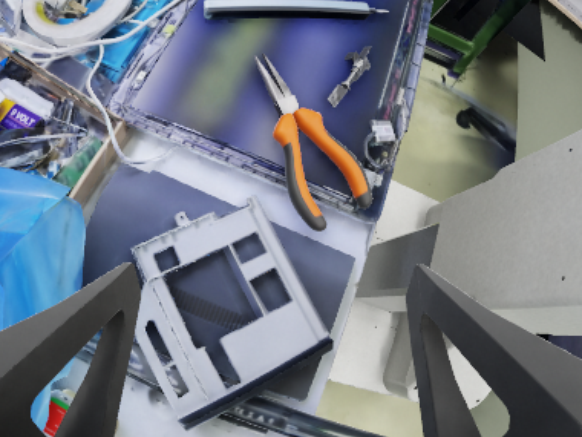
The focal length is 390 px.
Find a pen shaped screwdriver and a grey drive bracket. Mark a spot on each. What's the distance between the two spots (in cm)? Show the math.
Pen shaped screwdriver: at (293, 11), depth ≈ 35.9 cm
Grey drive bracket: at (291, 335), depth ≈ 29.5 cm
Difference across the image ≈ 29.3 cm
Depth difference = 35.9 - 29.5 = 6.4 cm
Distance = sqrt(difference across the image^2 + depth difference^2) = sqrt(29.3^2 + 6.4^2) = 30.0 cm
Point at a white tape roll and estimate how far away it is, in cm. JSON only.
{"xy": [118, 0], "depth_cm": 32.3}
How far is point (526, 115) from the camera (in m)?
1.492
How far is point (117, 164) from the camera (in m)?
0.313
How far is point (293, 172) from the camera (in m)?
0.315
